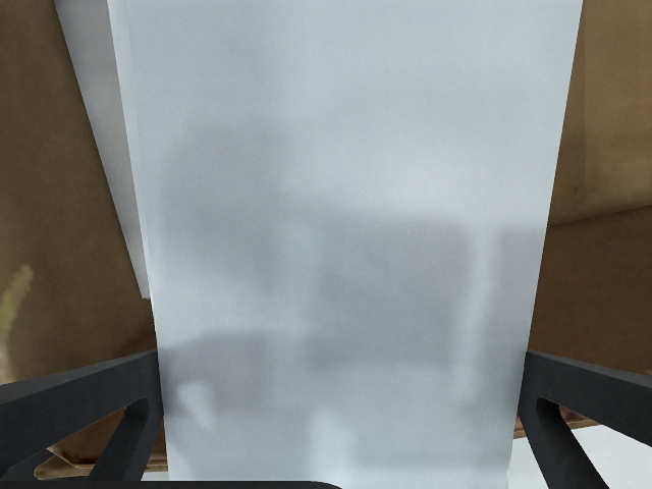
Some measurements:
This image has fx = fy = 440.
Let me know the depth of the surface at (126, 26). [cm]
9.5 centimeters

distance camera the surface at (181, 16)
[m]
0.093 meters

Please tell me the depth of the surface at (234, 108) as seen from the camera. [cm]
9.8 centimeters

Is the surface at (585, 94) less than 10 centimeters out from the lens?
no

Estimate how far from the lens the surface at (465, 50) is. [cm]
9.5 centimeters

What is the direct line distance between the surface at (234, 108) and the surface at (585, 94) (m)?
0.324 meters

